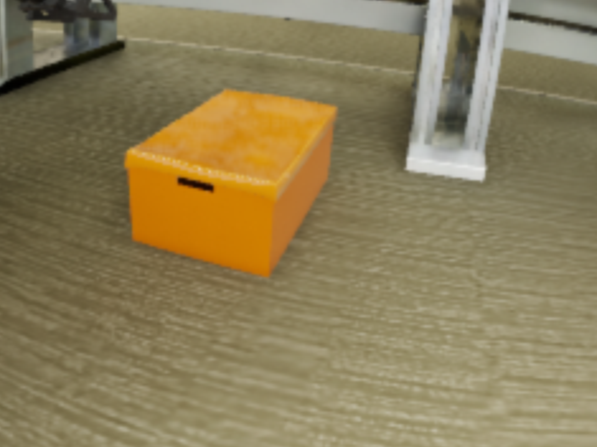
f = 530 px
In this image, the depth of the point at (339, 201) is roughly 105.9 cm.
The distance between the lens and the orange box lid seen at (229, 148) is 84.5 cm.
Comparing the point at (316, 217) with the point at (453, 161), the nearer to the camera is the point at (316, 217).
A straight line from the point at (339, 201) to the point at (557, 39) would be 72.6 cm long.
Of the point at (29, 397) and the point at (148, 105), the one farther from the camera is the point at (148, 105).
The point at (557, 39) is farther from the camera than the point at (516, 227) by 16.6 cm.
